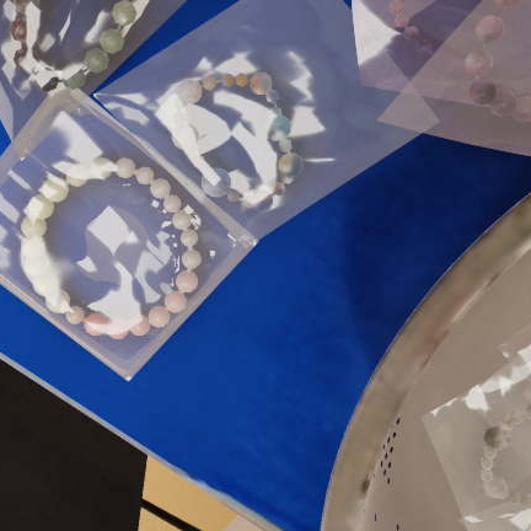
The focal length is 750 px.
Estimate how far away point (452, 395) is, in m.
0.29
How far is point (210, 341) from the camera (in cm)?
28.5
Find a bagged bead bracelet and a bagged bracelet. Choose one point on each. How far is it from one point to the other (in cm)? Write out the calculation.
Bagged bead bracelet: pixel (274, 130), depth ≈ 25.1 cm
Bagged bracelet: pixel (505, 439), depth ≈ 27.3 cm
Difference in the image plane ≈ 13.8 cm
Depth difference = 27.3 - 25.1 = 2.2 cm
Straight-line distance = sqrt(difference in the image plane^2 + depth difference^2) = sqrt(13.8^2 + 2.2^2) = 14.0 cm
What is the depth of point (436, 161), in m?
0.26
